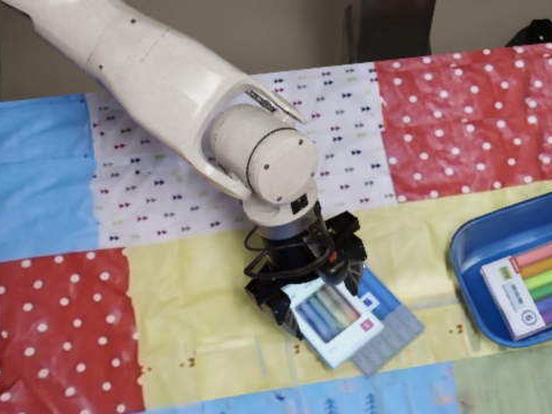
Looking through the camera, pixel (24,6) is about 1.29m away.
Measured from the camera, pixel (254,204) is 1.36m away.
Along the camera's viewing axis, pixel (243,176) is 1.29m out.
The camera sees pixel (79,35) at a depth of 1.29m.
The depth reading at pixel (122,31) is 1.29m.
